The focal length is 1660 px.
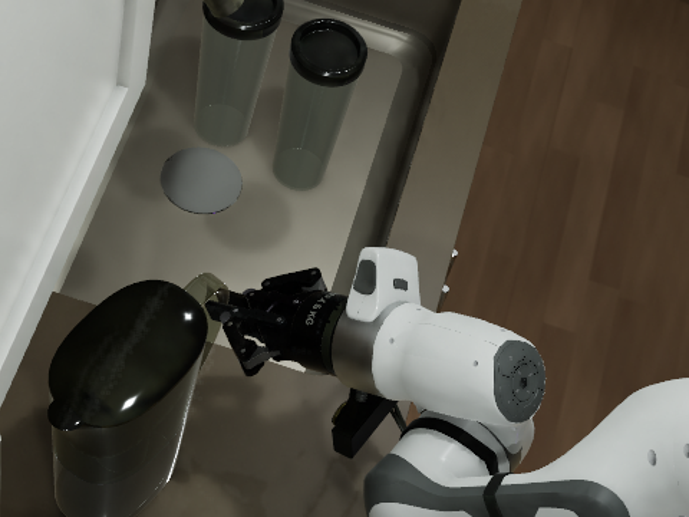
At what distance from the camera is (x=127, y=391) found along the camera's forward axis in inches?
57.27

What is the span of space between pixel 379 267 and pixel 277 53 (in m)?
0.93

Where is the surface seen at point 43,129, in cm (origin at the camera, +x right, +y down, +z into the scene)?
(-20.0, -8.6, 110.3)

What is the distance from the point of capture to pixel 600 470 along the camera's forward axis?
4.274 ft

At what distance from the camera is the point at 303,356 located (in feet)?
4.96

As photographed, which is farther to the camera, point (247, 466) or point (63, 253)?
point (247, 466)

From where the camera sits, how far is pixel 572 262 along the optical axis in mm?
3099

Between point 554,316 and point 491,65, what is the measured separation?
1.01m

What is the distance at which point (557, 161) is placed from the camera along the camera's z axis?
3229mm

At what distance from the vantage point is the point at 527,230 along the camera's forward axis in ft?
10.24

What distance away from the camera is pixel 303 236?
217.0 centimetres

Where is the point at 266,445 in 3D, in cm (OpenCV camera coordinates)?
(-8.2, 19.7, 174.1)

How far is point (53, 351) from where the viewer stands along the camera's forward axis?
175.9cm

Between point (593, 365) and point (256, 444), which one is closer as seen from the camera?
point (256, 444)

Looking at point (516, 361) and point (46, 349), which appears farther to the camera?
point (46, 349)

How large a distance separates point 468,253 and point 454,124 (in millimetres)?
1052

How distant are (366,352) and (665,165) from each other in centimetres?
194.0
